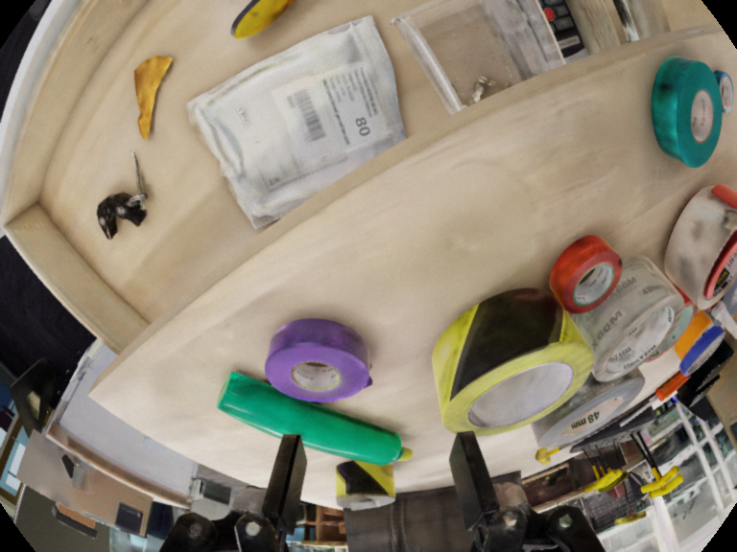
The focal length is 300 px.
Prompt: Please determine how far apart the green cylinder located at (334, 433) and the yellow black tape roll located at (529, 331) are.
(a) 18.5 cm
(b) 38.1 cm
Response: a

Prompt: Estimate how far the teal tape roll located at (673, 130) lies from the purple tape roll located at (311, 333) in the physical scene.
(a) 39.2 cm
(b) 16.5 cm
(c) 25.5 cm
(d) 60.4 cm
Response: c

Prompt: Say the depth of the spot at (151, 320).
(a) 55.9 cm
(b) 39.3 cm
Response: b

